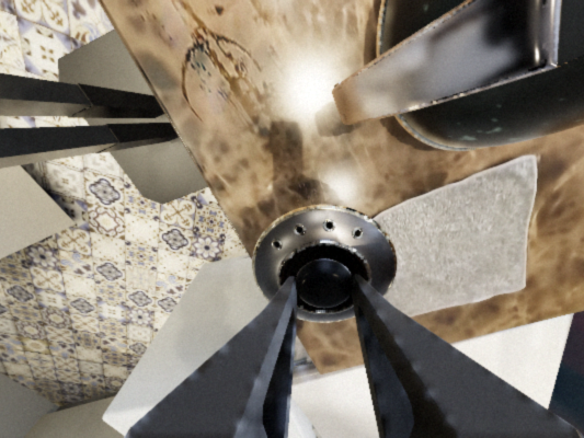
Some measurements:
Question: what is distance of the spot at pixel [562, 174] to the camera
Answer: 19.6 centimeters.

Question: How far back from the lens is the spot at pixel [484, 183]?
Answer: Its depth is about 20.1 centimeters.

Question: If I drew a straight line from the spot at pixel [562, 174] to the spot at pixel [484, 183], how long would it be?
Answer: Straight line: 8.3 centimeters.

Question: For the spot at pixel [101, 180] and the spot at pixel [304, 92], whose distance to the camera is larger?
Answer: Farther: the spot at pixel [101, 180]

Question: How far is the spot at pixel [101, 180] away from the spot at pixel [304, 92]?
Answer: approx 153.6 centimeters

